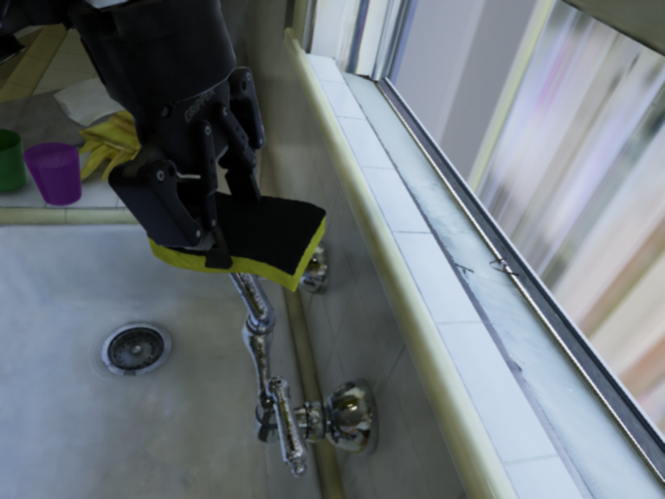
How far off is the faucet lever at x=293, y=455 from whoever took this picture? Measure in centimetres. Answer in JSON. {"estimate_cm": 31.9}
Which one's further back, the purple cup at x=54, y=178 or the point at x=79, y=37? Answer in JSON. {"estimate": "point at x=79, y=37"}
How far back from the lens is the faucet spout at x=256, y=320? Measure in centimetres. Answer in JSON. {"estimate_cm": 45.1}
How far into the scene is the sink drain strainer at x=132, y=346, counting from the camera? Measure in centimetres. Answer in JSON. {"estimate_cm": 80.0}
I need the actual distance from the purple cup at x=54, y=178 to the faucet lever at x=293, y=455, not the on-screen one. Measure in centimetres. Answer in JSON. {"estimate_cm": 61.7}
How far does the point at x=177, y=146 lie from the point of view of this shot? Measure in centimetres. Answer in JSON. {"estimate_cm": 24.7}
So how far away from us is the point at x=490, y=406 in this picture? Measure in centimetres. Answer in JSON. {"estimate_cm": 29.1}
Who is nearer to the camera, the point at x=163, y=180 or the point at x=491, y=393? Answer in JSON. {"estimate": "point at x=163, y=180"}
